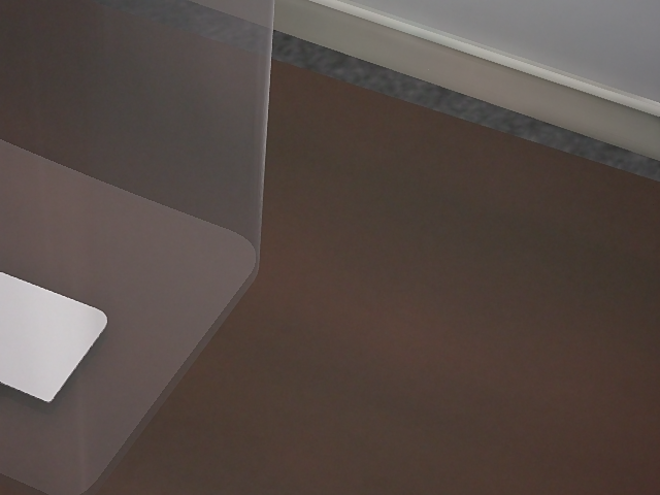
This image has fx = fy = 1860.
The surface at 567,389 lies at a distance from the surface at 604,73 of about 1201 mm.
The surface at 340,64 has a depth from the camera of 1767 mm.
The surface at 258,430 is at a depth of 475 mm.
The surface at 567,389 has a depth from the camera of 490 mm.
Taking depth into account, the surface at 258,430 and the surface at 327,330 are 40 mm apart.
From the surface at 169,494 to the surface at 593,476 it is 106 mm.
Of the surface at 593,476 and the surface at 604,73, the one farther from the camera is the surface at 604,73.
